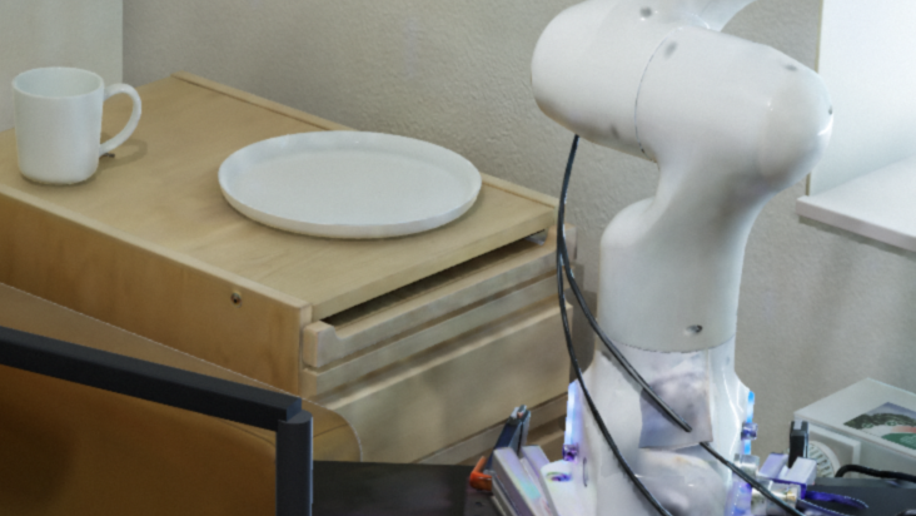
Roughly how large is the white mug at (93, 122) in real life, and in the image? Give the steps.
Physical span ≈ 12.6 cm
Edge pixels: (15, 129), (138, 119)
Span in pixels = √((138 - 15)² + (129 - 119)²) = 123 px
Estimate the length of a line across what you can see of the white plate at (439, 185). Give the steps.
Physical span ≈ 26.4 cm
Edge pixels: (219, 184), (481, 184)
Span in pixels = 481 - 219 = 262 px
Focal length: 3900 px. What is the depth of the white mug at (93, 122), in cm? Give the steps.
Depth = focal length · physical span / span in pixels = 3900 · 12.6 / 123 = 399.5 cm
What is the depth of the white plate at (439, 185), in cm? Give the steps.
Depth = focal length · physical span / span in pixels = 3900 · 26.4 / 262 = 393.0 cm
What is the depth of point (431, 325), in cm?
377.8
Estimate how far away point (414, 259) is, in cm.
377.2
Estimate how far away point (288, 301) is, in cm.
366.4
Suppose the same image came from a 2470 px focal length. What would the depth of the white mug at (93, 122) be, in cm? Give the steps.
Depth = focal length · physical span / span in pixels = 2470 · 12.6 / 123 = 253.0 cm
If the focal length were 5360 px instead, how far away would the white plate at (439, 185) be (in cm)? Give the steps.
Depth = focal length · physical span / span in pixels = 5360 · 26.4 / 262 = 540.1 cm
